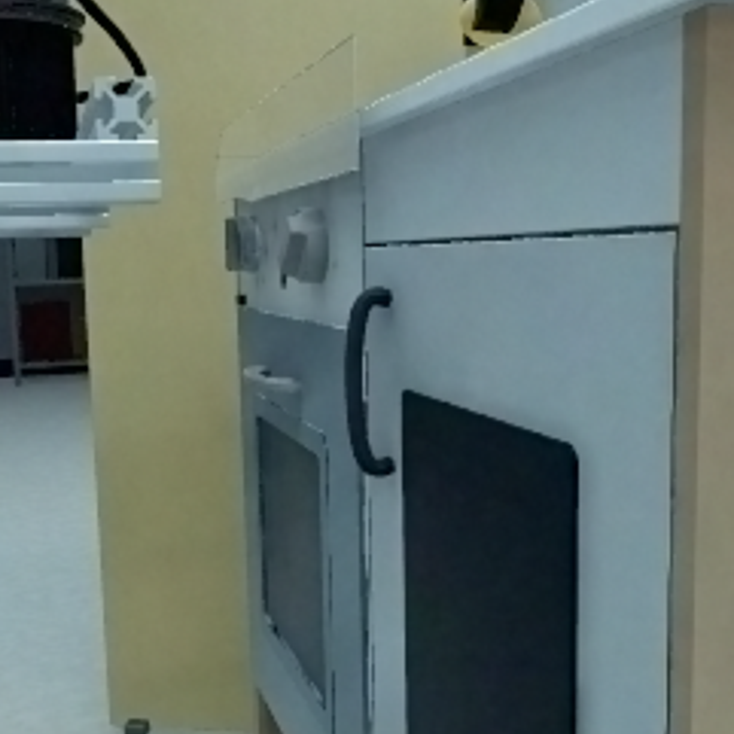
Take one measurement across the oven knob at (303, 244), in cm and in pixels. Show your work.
True size ≈ 4.3 cm
Edges: (303, 207), (303, 283)
Size in pixels = 283 - 207 = 76 px
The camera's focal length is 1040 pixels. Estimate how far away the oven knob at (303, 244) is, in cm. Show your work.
Distance from the camera = focal length * true size / size in pixels = 1040 * 4.3 / 76 = 58.8 cm
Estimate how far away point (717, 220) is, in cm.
26.0
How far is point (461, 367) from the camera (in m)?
0.415
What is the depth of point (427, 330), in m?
0.448
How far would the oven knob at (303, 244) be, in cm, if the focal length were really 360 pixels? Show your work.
Distance from the camera = focal length * true size / size in pixels = 360 * 4.3 / 76 = 20.4 cm
